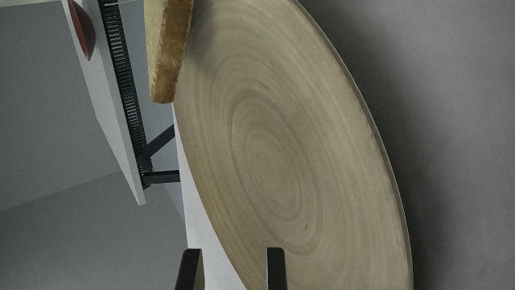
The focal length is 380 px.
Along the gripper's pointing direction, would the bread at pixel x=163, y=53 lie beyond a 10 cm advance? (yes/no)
yes
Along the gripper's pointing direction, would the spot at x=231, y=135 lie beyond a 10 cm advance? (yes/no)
yes
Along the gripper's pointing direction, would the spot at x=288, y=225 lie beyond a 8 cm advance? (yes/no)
yes
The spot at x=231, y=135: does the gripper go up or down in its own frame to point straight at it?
down
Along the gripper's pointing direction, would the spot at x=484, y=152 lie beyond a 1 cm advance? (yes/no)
yes
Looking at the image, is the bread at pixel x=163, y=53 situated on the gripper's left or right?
left
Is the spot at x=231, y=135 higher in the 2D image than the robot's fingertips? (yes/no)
yes
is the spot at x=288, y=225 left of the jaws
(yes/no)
no
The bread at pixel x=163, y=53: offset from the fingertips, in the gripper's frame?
left by 5.8 cm, up by 3.4 cm, forward by 16.3 cm
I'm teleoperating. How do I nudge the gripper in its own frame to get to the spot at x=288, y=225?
right by 3.3 cm, down by 9.1 cm, forward by 12.3 cm
